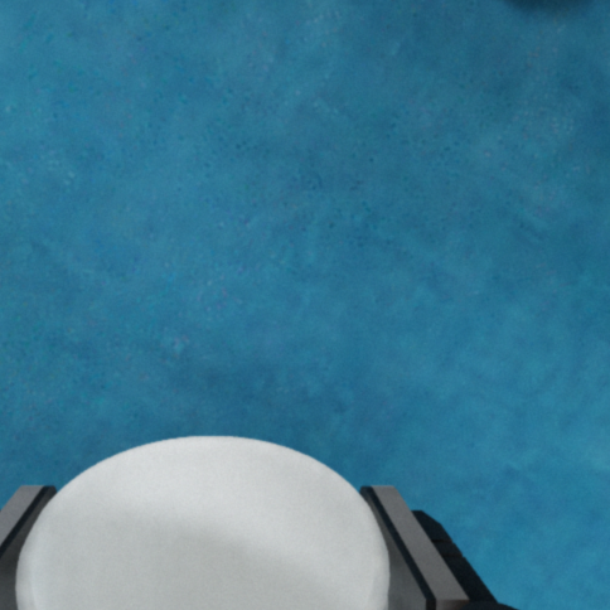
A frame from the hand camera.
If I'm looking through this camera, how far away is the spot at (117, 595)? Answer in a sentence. From the viewpoint of this photo, the spot at (117, 595) is 123 mm away.
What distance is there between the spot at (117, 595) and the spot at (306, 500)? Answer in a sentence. The segment joining the spot at (117, 595) and the spot at (306, 500) has a length of 53 mm.
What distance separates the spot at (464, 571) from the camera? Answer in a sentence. The distance from the camera to the spot at (464, 571) is 96 mm.
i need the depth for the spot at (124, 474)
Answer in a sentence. The image puts the spot at (124, 474) at a depth of 121 mm.
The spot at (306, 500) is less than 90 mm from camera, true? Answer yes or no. No.
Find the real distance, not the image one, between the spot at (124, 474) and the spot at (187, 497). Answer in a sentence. distance from the spot at (124, 474) to the spot at (187, 497) is roughly 20 mm
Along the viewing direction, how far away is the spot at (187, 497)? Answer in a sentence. Measured from the camera, the spot at (187, 497) is 133 mm away.
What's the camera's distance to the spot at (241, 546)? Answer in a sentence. The image puts the spot at (241, 546) at a depth of 137 mm.
